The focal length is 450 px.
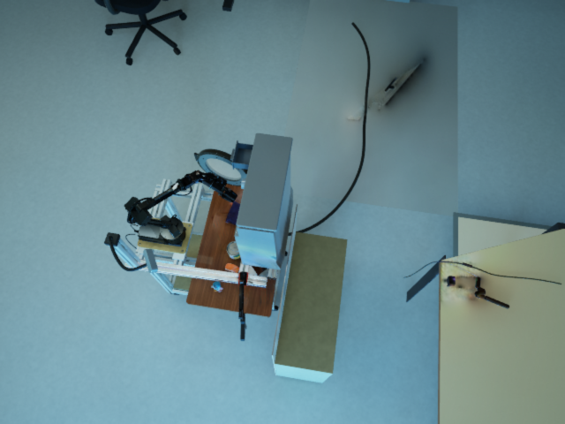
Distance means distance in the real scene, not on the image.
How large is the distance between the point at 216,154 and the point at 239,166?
0.579 feet

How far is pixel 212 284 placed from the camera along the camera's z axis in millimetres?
1944

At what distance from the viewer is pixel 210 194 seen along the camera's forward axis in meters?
2.160

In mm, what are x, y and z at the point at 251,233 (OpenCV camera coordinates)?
(-110, 76, 1568)

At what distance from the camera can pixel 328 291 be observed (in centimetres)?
208.4

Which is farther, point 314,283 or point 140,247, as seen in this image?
point 314,283

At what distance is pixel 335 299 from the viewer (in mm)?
2067

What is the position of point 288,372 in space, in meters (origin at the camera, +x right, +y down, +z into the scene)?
(0.028, 0.789, 2.207)

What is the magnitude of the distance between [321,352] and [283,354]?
16.7 cm

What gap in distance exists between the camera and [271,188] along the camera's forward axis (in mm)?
1592

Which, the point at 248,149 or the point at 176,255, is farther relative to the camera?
the point at 176,255

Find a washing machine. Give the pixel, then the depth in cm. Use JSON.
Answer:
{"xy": [259, 243], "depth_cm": 165.0}

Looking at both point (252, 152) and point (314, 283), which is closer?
point (252, 152)

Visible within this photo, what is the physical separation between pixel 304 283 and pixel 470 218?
1.378m

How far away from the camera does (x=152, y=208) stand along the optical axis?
83.44 inches

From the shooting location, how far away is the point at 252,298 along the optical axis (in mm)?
1919

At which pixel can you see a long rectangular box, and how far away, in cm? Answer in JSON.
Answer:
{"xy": [313, 340], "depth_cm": 199.1}

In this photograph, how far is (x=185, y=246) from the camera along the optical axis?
6.432ft

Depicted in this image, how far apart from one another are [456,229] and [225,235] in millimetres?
1581
